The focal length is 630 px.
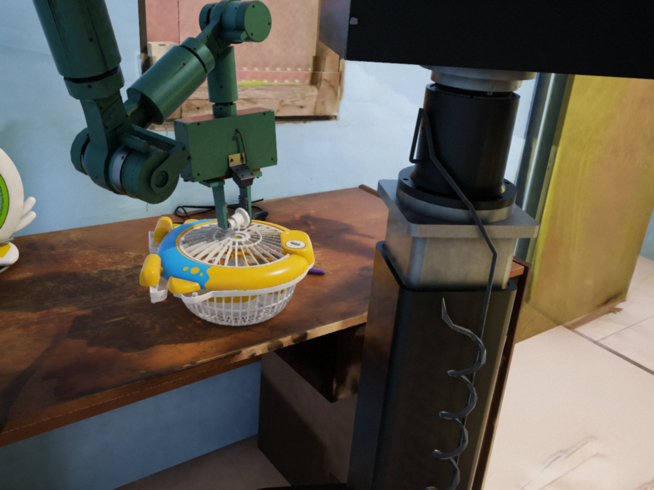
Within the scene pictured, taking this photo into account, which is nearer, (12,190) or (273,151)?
(273,151)

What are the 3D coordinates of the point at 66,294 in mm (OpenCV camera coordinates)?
(-441, 84, 1069)

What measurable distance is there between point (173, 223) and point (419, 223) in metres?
0.743

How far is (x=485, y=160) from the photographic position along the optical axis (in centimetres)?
66.4

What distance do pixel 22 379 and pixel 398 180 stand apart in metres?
0.571

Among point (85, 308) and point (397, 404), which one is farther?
point (85, 308)

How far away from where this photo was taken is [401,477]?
80.4 centimetres

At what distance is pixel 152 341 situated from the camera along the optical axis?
96.1cm

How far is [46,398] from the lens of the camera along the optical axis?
82.1cm

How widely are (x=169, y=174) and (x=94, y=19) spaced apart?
7.17 inches

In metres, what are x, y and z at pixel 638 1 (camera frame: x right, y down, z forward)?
(0.290, -0.227, 0.588)

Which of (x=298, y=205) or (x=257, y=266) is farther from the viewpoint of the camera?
(x=298, y=205)

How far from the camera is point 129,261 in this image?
120.3 centimetres

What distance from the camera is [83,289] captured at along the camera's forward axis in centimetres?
109.2

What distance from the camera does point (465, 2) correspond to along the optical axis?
1.847 feet

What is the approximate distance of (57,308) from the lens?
3.373 feet

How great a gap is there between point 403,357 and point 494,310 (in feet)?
0.385
